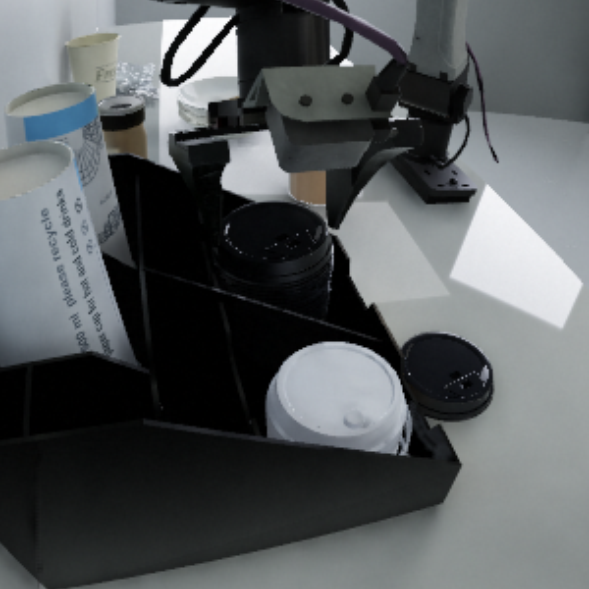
[request] Compute the depth of point <97, 179> in camera coordinates. [cm]
[reply] 33.1 cm
[request] What distance separates point <415, 244> from point <291, 336>? [cm]
[reply] 26.2 cm
[request] Of point <521, 446> and point <458, 523>, is the latter farther from the camera?
[reply] no
[request] how far point <574, 578> from point <458, 523>
[cm]
[reply] 9.3 cm
